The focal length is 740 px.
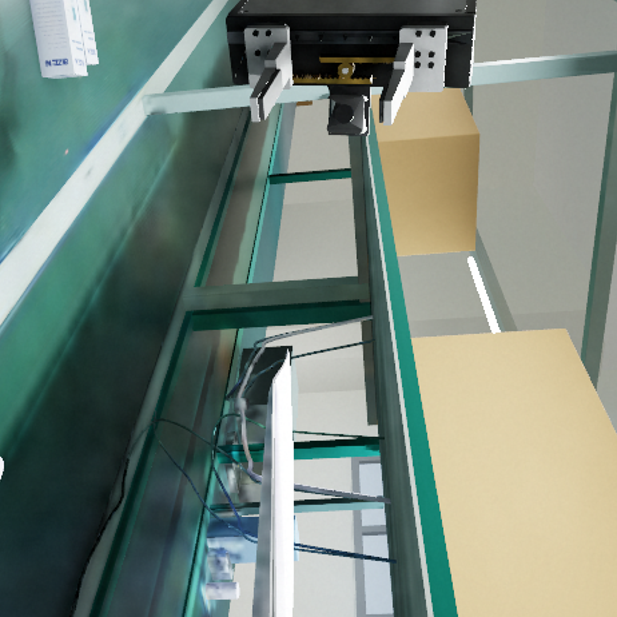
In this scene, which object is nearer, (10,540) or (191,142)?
(10,540)

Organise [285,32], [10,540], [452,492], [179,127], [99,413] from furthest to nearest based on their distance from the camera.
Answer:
[179,127] > [99,413] > [452,492] > [10,540] > [285,32]

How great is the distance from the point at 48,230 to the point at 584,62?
1.02 meters

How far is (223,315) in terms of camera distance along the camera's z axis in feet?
5.52

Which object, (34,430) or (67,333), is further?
(67,333)

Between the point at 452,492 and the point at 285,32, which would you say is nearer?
the point at 285,32

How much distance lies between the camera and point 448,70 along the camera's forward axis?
0.46 meters

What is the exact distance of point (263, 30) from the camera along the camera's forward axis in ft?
1.48

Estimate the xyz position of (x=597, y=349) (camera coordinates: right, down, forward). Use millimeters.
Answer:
(662, 93, 1716)

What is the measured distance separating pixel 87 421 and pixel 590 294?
1.13m

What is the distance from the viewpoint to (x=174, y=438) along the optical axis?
147.7cm

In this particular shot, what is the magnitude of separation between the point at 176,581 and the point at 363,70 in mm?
1205

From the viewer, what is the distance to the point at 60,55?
963 mm

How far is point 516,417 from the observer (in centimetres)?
96.8

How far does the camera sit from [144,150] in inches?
57.22

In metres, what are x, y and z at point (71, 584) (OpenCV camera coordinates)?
(-0.309, 0.359, 0.962)

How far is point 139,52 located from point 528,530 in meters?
1.13

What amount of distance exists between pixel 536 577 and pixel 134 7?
4.031ft

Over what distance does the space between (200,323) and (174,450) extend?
1.096 ft

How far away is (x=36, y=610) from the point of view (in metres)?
0.86

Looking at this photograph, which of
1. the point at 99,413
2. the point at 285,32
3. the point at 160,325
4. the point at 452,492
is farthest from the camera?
the point at 160,325

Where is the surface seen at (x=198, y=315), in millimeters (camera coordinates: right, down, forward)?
(-250, 17, 1684)

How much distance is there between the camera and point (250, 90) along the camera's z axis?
1.43m
